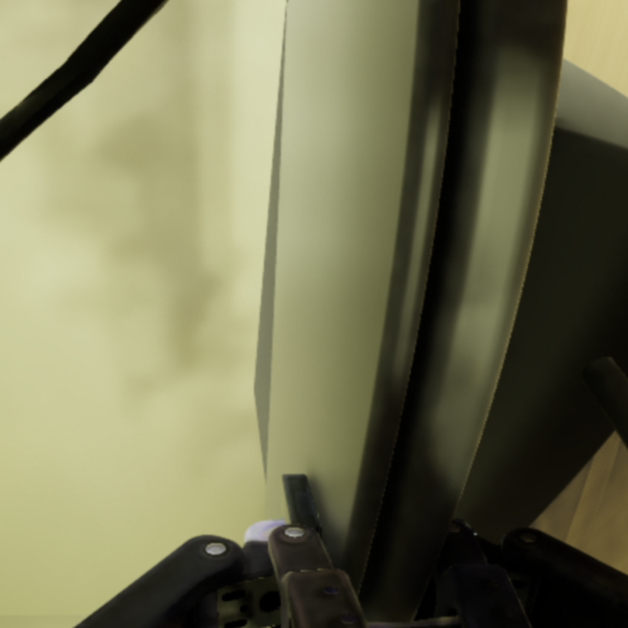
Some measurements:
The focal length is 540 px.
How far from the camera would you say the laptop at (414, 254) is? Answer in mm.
That's 76 mm.
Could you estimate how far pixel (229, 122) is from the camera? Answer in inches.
It's roughly 44.1 in from the lens.
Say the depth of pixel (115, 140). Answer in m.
Roughly 1.083 m from the viewpoint.
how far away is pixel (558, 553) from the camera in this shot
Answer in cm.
10.6 cm, roughly.
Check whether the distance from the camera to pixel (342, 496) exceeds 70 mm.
Yep
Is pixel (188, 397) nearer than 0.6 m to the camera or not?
Nope
